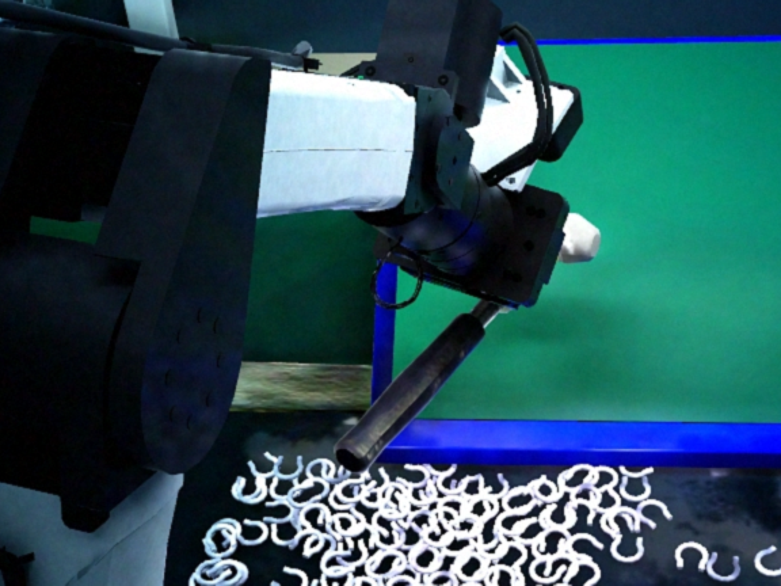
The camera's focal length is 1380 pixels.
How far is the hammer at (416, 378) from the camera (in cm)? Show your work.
Real size ≈ 2.3 cm
Endpoints: (405, 368), (435, 395)
Apparent size = √((435 − 405)² + (395 − 368)²) = 40 px
Depth = focal length × real size ÷ apparent size = 1380 × 2.3 ÷ 40 = 79.3 cm
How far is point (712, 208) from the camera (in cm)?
103.2
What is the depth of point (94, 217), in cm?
44.2
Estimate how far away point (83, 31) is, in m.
0.429
